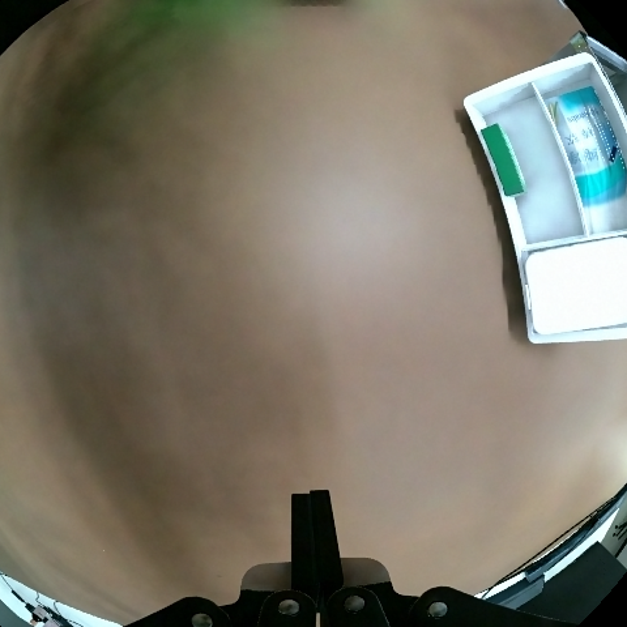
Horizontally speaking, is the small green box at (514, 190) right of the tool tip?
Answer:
yes
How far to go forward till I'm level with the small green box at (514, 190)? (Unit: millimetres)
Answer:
116 millimetres from the fingertips.
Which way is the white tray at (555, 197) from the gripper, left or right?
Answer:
The answer is right.
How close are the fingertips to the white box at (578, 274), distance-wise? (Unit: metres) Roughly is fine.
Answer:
I estimate 0.26 metres.
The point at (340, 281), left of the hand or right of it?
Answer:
I'm going with right.
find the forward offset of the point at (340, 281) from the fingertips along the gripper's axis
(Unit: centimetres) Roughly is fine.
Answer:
15 centimetres or so.
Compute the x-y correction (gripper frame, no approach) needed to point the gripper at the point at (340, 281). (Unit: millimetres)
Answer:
Shift 33 millimetres to the right and 78 millimetres up.
